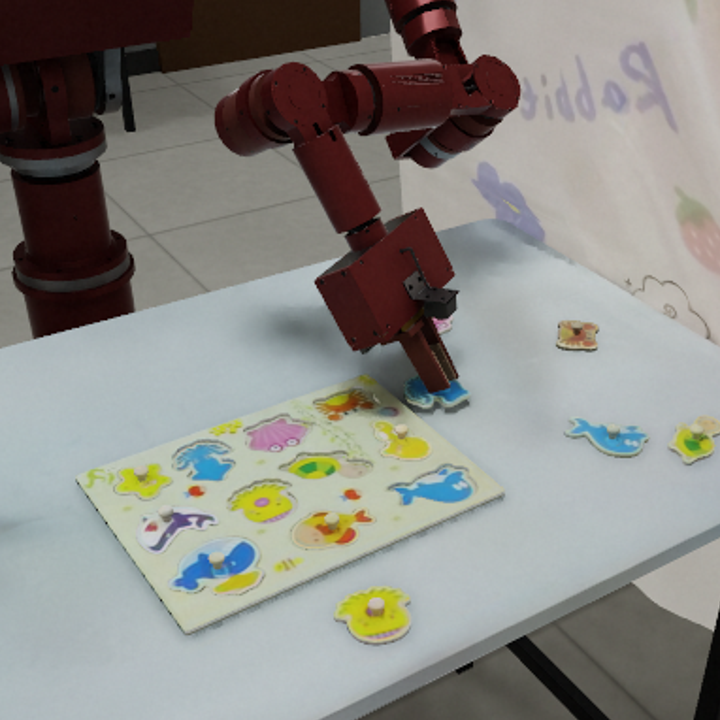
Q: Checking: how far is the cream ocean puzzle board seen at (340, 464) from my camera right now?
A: About 963 mm.
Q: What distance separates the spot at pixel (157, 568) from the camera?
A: 848 mm from the camera.
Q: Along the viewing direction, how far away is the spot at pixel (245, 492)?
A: 932 mm from the camera.
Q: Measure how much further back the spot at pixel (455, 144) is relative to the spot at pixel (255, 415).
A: Depth difference is 177 mm.
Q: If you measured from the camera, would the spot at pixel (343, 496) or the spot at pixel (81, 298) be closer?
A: the spot at pixel (343, 496)
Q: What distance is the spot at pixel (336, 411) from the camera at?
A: Close to 1034 mm.
